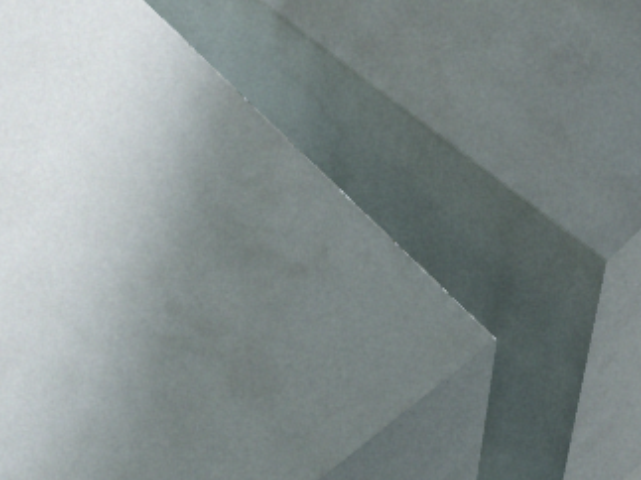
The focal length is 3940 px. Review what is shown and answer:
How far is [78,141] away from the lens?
1.541 metres

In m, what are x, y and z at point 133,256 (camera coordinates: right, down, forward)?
(-0.072, 0.006, 1.514)

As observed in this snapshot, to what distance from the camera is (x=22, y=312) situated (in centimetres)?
150.0

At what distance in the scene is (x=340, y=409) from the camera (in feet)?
4.856

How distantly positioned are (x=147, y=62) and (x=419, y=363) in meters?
0.173

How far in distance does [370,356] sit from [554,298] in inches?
5.46

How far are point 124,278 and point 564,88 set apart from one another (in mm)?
210

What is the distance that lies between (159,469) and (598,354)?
238mm

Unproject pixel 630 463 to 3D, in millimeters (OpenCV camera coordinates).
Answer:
(138, 99, 1751)

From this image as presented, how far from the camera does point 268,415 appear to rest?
1.479 metres

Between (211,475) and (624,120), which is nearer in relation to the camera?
(211,475)

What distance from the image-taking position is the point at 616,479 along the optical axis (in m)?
1.750

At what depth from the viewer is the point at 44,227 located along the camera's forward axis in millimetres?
1520

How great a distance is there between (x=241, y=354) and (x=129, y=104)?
0.121 m

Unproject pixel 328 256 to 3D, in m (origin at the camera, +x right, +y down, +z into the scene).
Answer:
(0.003, 0.006, 1.515)

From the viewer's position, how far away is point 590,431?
5.513 feet

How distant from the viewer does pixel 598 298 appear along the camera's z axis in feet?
5.192

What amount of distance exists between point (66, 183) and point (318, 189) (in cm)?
9.8

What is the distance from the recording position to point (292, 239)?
1519 millimetres
